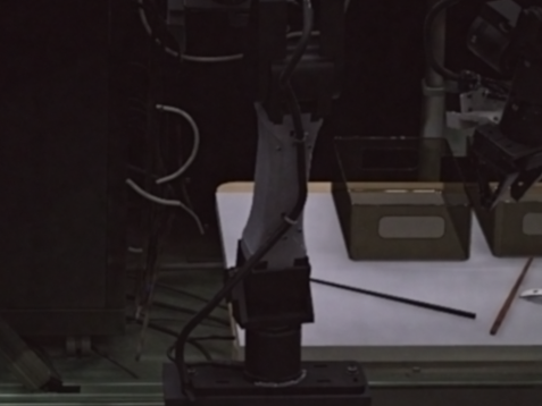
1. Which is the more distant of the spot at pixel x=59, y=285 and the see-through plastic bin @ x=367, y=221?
the spot at pixel x=59, y=285
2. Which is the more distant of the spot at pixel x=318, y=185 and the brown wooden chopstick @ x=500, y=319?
the spot at pixel x=318, y=185
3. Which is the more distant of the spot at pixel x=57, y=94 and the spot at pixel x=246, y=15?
the spot at pixel x=57, y=94
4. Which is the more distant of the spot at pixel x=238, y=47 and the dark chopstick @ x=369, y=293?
the spot at pixel x=238, y=47
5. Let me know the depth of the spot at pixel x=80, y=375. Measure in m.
approximately 4.20m
